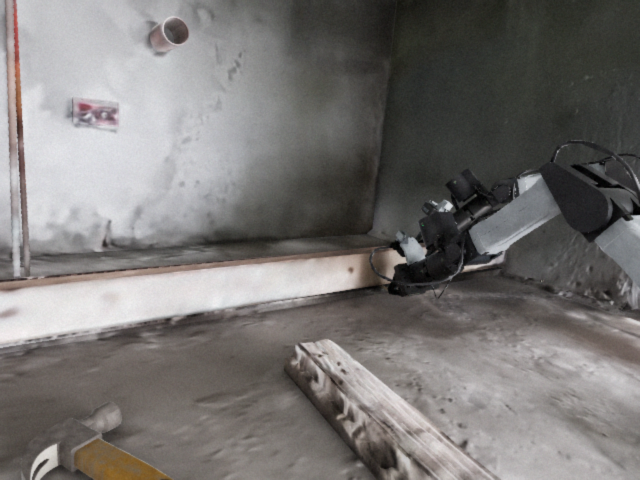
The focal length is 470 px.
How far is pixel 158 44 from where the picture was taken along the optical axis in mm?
1216

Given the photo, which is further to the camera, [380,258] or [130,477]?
[380,258]

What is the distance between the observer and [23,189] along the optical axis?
88.8 cm

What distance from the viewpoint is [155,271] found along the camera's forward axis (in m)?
0.798

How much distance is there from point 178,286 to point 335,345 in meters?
0.298

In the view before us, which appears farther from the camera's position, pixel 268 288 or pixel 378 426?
pixel 268 288

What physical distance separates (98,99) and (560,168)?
107.1cm

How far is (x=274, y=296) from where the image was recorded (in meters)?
0.938

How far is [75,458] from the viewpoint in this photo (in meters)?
0.459

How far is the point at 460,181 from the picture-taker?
1.168m

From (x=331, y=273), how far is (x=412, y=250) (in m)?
0.182

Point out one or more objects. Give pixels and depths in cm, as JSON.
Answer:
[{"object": "small rectangular box", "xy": [94, 114], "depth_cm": 119.5}, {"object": "rough wooden batten", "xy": [356, 391], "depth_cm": 58.7}, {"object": "short pipe stub", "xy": [172, 25], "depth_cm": 122.5}, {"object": "thin straight rod", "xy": [11, 36], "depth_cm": 65.3}]

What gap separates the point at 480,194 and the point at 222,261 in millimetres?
667

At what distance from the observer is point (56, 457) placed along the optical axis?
46.7 centimetres

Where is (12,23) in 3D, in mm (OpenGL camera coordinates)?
(-425, 299, -651)

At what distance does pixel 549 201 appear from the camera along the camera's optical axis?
28.17 inches

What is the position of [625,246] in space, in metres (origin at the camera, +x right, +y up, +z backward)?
(0.405, -0.009, -0.623)

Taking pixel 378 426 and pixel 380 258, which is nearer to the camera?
pixel 378 426
